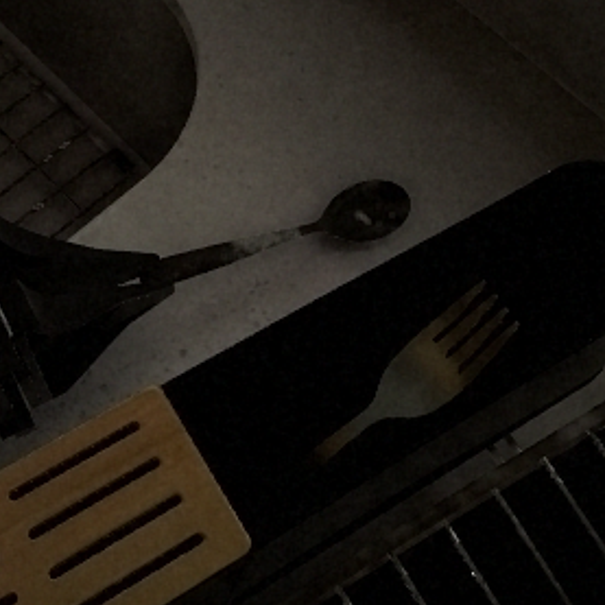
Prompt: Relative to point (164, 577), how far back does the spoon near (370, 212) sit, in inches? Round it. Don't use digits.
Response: Eleven inches.

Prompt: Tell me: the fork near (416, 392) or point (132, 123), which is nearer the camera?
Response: The fork near (416, 392).

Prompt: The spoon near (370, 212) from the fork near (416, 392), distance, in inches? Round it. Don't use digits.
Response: Nine inches.

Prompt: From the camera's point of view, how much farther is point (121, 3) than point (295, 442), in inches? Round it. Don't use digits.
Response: Nine inches.

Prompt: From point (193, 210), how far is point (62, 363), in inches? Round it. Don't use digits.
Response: Five inches.

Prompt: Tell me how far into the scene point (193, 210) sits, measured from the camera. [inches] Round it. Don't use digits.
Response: Twenty-four inches.

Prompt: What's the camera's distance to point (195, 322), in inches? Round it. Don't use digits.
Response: Twenty-three inches.

